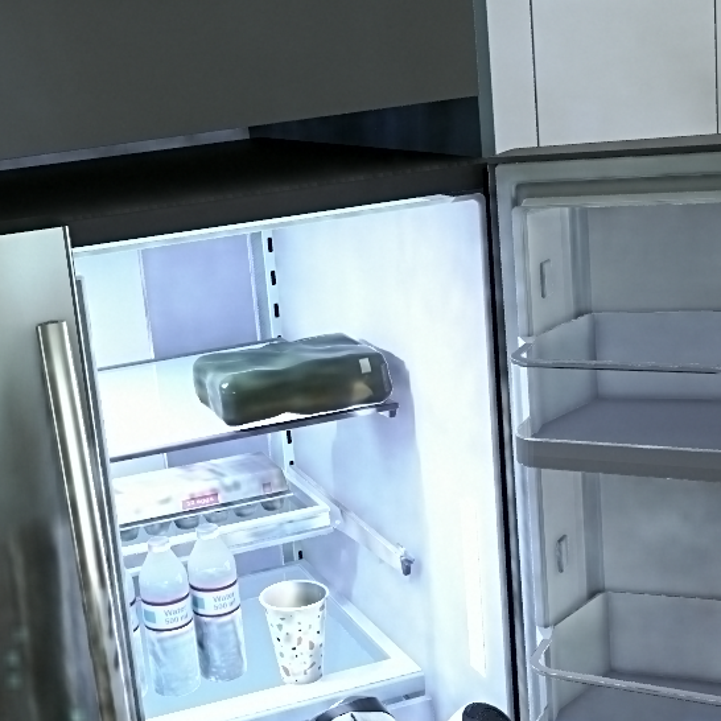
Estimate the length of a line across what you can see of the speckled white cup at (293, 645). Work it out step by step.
Physical size ~ 13.1 cm
Opposite edges: (293, 580), (293, 683)
Apparent size = 683 - 580 = 103 px
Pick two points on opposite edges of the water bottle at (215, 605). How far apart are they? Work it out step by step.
Physical size ~ 19.0 cm
Opposite edges: (208, 539), (224, 681)
Apparent size = sqrt((224 - 208)**2 + (681 - 539)**2) = 143 px
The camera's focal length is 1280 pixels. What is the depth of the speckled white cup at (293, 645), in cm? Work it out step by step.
Depth = focal length * physical size / apparent size = 1280 * 13.1 / 103 = 162.8 cm
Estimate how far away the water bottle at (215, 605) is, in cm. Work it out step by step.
Depth = focal length * physical size / apparent size = 1280 * 19.0 / 143 = 170.1 cm
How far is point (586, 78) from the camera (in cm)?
180.9
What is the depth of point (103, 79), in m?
1.176
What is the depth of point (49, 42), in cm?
115.4
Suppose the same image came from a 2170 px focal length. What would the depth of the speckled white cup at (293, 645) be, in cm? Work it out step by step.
Depth = focal length * physical size / apparent size = 2170 * 13.1 / 103 = 276.0 cm
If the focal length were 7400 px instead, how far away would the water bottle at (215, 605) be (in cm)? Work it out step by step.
Depth = focal length * physical size / apparent size = 7400 * 19.0 / 143 = 983.2 cm
